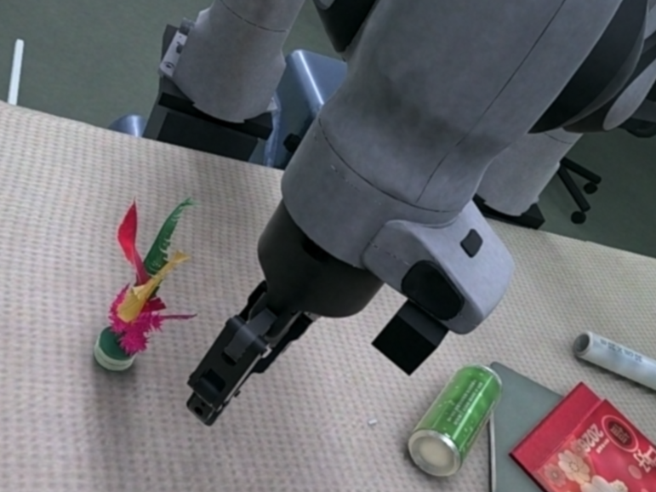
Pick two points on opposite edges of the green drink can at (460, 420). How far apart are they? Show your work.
True size: about 5.4 cm
Endpoints: (432, 404), (480, 432)
Size in the image = sqrt((480 - 432)^2 + (432 - 404)^2) = 56 px
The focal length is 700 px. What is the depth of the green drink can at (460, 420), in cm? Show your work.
Distance = focal length * true size / size in the image = 700 * 5.4 / 56 = 67.5 cm
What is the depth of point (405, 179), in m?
0.318
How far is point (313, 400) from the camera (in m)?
0.726
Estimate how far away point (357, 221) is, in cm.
33.7
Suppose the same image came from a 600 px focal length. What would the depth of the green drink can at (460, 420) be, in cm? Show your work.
Distance = focal length * true size / size in the image = 600 * 5.4 / 56 = 57.9 cm
